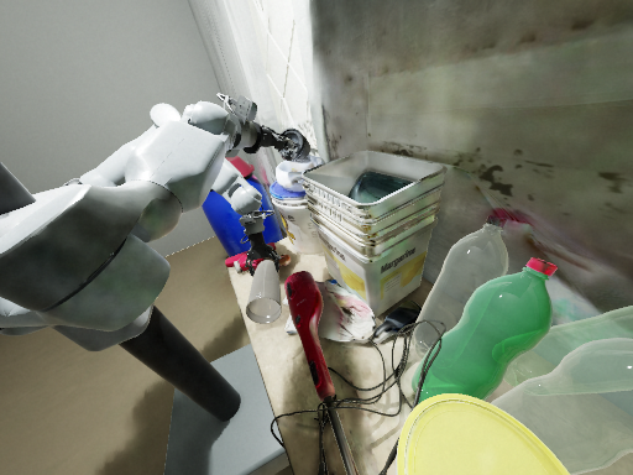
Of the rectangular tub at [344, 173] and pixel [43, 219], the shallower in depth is pixel [43, 219].
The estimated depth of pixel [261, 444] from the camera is 37.4 in.
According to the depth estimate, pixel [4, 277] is 6.1 in from the camera.
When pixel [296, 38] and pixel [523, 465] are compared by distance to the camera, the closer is pixel [523, 465].
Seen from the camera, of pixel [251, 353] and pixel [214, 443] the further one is pixel [251, 353].
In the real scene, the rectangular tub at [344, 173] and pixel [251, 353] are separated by 46.1 in, point to point.
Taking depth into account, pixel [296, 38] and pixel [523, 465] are 58.3 in apart.
